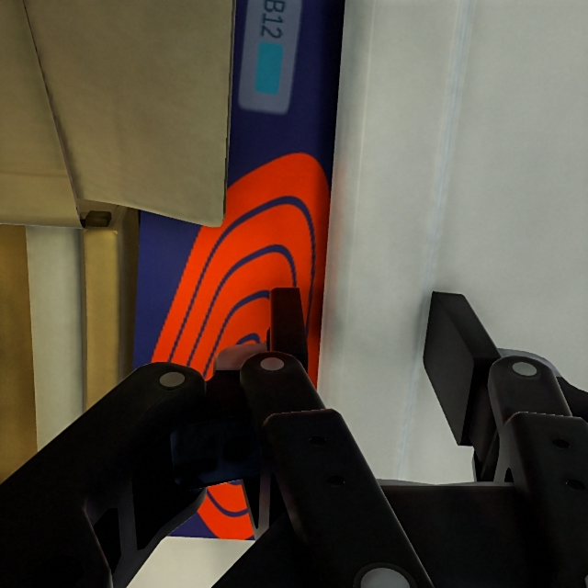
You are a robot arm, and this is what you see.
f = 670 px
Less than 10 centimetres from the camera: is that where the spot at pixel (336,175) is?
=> no
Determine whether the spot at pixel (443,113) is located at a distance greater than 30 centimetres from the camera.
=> no
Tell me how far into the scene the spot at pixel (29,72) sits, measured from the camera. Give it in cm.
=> around 12.4 centimetres
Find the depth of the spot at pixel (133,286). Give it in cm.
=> around 19.9 centimetres
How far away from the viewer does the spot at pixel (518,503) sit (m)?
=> around 0.096 metres
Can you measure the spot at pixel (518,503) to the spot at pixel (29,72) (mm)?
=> around 112 millimetres
